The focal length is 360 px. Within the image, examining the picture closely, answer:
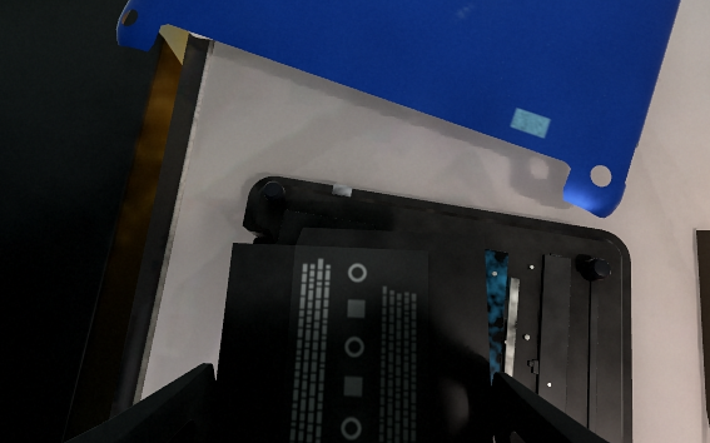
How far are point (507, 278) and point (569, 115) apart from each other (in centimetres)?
8.0

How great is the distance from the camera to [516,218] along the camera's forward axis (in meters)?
0.172

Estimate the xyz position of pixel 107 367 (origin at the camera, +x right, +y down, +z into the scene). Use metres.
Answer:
(-0.178, 0.105, 0.254)

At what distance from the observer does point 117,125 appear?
28.0 centimetres

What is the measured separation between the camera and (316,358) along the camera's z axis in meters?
0.105

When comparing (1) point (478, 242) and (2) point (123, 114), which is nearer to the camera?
(1) point (478, 242)

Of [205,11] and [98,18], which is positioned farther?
[98,18]

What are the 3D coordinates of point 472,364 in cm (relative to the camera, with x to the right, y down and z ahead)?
(3.5, 4.2, 10.6)

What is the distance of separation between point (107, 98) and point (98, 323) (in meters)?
0.175

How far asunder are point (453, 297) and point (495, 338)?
57 millimetres

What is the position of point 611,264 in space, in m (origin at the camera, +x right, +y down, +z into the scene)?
(0.114, 0.019, 0.162)

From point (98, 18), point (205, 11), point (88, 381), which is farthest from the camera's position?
point (98, 18)

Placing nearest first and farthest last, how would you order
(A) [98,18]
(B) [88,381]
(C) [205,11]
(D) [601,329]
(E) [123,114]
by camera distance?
1. (D) [601,329]
2. (C) [205,11]
3. (B) [88,381]
4. (E) [123,114]
5. (A) [98,18]

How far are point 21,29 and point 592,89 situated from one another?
426 mm

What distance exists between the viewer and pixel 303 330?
0.107m

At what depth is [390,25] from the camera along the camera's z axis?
179 millimetres

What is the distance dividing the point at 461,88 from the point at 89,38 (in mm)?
315

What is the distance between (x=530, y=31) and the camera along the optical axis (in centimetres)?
17.7

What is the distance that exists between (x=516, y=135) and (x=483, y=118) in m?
0.017

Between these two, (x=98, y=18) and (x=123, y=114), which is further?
(x=98, y=18)

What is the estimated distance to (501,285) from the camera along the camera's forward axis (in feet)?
0.519

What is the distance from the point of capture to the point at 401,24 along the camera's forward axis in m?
0.179

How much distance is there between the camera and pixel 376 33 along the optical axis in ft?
0.586
